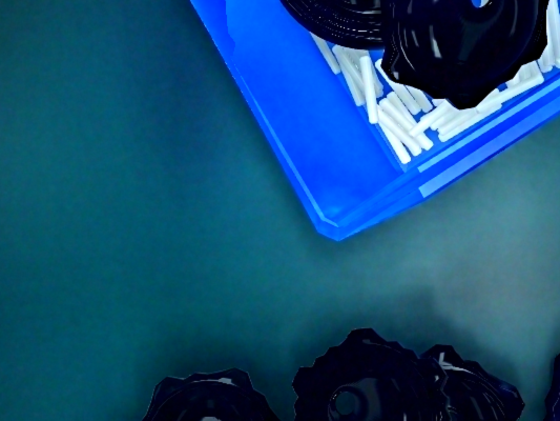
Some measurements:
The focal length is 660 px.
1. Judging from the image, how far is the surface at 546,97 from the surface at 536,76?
0.058 metres
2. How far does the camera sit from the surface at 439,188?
0.130 metres
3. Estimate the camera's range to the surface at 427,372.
0.180 metres
